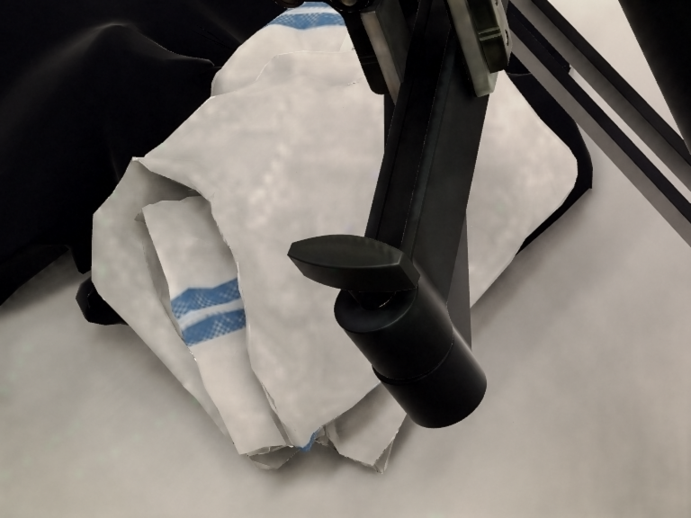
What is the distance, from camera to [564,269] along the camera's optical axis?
0.885 meters

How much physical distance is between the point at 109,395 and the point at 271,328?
0.139 meters

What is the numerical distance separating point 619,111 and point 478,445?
208mm

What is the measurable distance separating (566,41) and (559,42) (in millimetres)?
14

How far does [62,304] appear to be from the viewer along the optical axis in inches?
39.64

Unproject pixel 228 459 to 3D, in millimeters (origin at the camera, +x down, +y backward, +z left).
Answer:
(88, -900, 52)

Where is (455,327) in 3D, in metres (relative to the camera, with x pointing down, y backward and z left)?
(0.021, -0.613, -0.033)

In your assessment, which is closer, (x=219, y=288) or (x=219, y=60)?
(x=219, y=288)

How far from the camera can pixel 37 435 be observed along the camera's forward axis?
0.958 m

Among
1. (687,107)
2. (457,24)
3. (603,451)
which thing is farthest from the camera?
(603,451)

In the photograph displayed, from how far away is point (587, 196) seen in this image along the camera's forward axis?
90.5cm

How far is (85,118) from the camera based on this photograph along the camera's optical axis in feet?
3.169

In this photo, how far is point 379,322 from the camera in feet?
1.883

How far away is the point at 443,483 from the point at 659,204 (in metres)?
0.232

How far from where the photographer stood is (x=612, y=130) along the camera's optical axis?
2.148 ft

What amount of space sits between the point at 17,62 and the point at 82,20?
46 millimetres

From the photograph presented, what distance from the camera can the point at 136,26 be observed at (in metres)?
0.992

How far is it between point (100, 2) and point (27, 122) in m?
0.073

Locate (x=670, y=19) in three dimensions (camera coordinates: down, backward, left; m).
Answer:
(-0.055, -0.466, -0.074)

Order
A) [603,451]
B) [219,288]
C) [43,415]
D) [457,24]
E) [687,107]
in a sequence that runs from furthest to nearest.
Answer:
[43,415], [219,288], [603,451], [457,24], [687,107]

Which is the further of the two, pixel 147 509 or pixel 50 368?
pixel 50 368

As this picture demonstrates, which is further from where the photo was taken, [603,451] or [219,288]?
[219,288]

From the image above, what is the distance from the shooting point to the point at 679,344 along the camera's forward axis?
0.835 m
